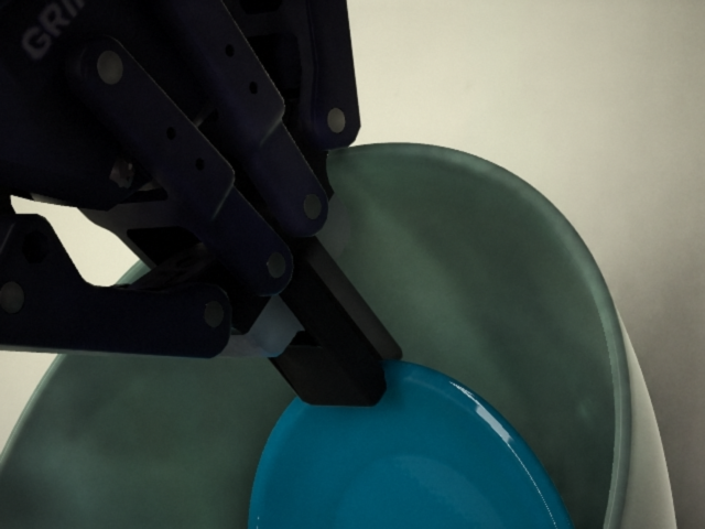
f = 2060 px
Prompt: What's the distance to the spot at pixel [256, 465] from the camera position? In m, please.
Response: 0.48

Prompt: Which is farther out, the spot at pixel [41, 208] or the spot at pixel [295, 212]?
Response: spot at pixel [41, 208]

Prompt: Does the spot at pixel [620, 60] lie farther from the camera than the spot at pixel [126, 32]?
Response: yep

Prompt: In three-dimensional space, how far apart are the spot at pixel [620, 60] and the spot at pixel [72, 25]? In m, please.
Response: 0.20

